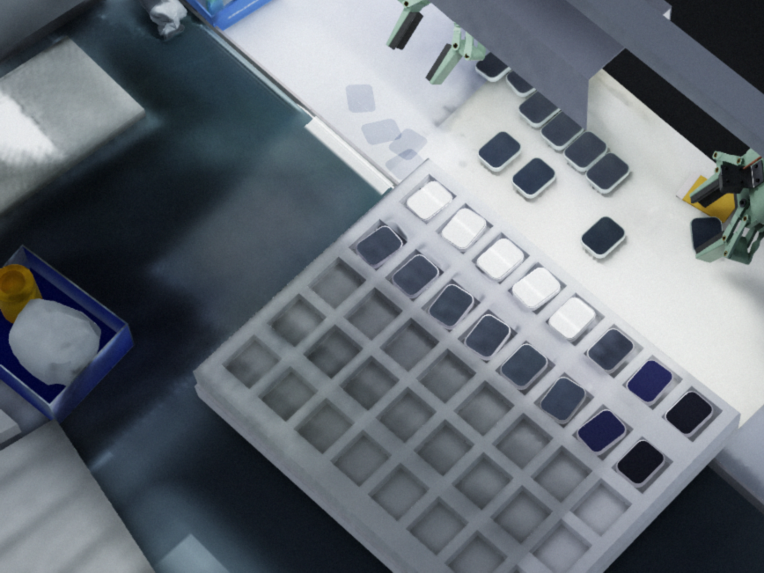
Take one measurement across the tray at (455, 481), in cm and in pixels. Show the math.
True size ≈ 47.0 cm
Opposite edges: (314, 259), (626, 540)
Size in pixels = √((626 - 314)² + (540 - 259)²) = 420 px
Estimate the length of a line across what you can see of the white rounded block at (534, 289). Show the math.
True size ≈ 4.7 cm
Opposite edges: (520, 301), (553, 276)
Size in pixels = √((553 - 520)² + (301 - 276)²) = 41 px
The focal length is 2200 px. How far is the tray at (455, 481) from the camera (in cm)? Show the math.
Distance = focal length × true size / size in pixels = 2200 × 47.0 / 420 = 246.2 cm
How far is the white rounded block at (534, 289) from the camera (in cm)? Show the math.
Distance = focal length × true size / size in pixels = 2200 × 4.7 / 41 = 252.2 cm
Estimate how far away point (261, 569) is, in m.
2.34
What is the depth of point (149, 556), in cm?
235.5
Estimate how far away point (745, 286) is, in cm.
250.4
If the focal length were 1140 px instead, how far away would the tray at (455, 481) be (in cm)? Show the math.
Distance = focal length × true size / size in pixels = 1140 × 47.0 / 420 = 127.6 cm
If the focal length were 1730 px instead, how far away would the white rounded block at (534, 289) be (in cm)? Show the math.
Distance = focal length × true size / size in pixels = 1730 × 4.7 / 41 = 198.3 cm
